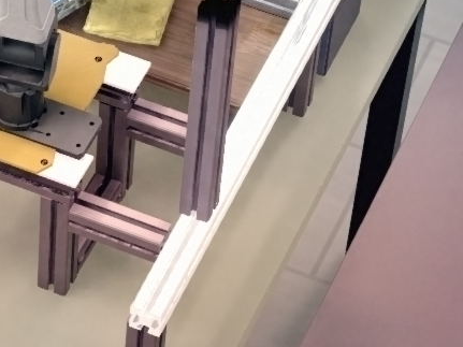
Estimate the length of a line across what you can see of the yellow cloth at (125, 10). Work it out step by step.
True span ≈ 10.3 cm
Edge pixels: (91, 4), (167, 19)
Span in the image = √((167 − 91)² + (19 − 4)²) = 77 px
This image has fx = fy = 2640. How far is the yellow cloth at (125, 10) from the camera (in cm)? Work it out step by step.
Distance = focal length × true span ÷ span in the image = 2640 × 10.3 ÷ 77 = 353.1 cm
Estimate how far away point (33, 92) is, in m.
3.175
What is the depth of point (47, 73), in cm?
315.6
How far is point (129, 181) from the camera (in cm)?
345.4
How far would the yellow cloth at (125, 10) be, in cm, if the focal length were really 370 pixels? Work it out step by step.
Distance = focal length × true span ÷ span in the image = 370 × 10.3 ÷ 77 = 49.5 cm
